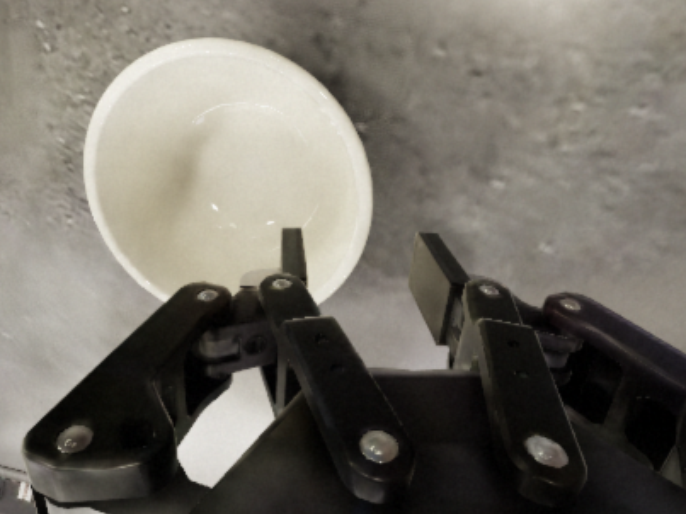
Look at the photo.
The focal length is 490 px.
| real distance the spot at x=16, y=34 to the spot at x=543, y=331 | 29.1 centimetres |
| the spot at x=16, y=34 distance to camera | 24.4 centimetres |
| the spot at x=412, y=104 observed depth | 24.5 centimetres |
